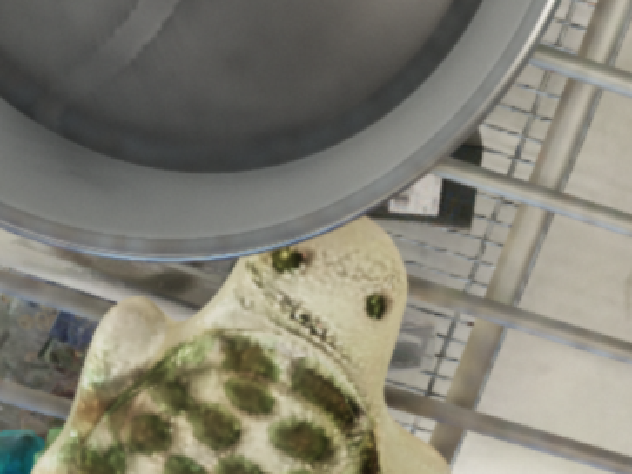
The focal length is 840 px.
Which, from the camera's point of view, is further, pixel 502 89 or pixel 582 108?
pixel 582 108

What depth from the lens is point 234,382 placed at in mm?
110

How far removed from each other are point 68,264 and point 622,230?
569 mm

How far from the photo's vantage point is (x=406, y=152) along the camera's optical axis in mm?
99

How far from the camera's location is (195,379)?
0.112 m

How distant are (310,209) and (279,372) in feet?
0.077

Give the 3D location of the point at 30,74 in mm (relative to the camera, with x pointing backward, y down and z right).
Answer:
(-126, -24, -42)

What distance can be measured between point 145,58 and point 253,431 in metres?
0.056

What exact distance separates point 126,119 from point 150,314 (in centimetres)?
2.9

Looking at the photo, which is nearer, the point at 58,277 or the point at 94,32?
the point at 94,32

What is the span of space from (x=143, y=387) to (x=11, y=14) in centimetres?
5.7

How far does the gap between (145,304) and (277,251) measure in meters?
0.023

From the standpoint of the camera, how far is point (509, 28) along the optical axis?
94 millimetres

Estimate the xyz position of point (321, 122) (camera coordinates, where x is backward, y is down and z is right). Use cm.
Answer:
(-12.4, -1.7, 0.1)

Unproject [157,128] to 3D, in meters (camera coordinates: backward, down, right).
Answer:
(-0.127, -0.016, -0.023)

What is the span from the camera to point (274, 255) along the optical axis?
0.113 meters

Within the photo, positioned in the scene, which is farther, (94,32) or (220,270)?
(220,270)

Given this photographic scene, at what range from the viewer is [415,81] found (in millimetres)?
119

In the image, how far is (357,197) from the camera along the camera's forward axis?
9.8 centimetres

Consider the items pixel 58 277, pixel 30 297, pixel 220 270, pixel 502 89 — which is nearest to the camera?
pixel 502 89

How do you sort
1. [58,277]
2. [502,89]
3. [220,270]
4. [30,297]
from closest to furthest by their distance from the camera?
[502,89]
[30,297]
[58,277]
[220,270]

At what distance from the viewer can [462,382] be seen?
140mm

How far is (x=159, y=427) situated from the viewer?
112mm
